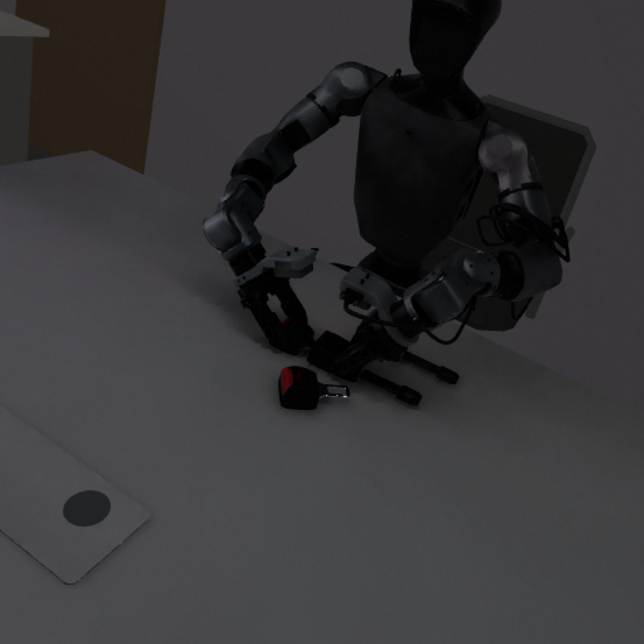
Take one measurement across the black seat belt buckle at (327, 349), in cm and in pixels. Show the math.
Actual size ≈ 5.5 cm
Endpoints: (314, 366), (339, 336)
Size in pixels = √((339 − 314)² + (366 − 336)²) = 39 px
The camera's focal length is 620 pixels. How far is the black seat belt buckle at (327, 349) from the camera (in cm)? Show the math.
Distance = focal length × actual size / size in pixels = 620 × 5.5 / 39 = 87.4 cm
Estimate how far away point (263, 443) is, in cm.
68.7
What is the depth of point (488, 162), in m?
0.922
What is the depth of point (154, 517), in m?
0.568
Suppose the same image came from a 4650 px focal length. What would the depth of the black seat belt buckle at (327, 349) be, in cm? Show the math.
Distance = focal length × actual size / size in pixels = 4650 × 5.5 / 39 = 655.8 cm
